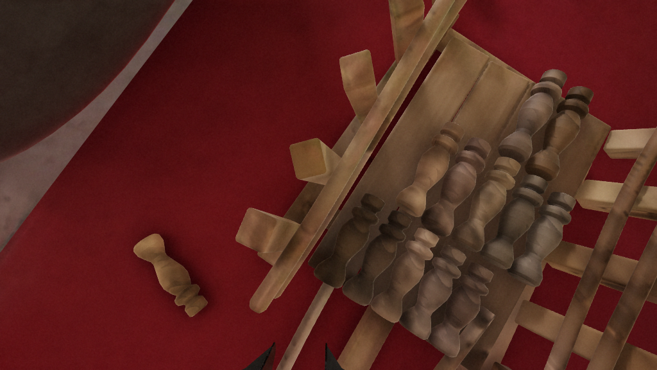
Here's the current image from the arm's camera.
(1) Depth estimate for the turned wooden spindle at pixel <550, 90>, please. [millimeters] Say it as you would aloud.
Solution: Two hundred forty millimetres.
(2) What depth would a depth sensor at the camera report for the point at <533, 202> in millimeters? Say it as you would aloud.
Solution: Two hundred thirty-two millimetres.
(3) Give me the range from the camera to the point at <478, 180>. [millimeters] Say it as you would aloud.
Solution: Two hundred fifty millimetres.
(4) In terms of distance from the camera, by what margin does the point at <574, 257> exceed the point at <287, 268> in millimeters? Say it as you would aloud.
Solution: Sixty-four millimetres.
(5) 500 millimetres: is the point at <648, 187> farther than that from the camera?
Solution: No.
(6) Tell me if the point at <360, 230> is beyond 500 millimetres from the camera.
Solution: No.
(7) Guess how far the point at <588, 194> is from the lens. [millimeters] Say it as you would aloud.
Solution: Two hundred forty-eight millimetres.
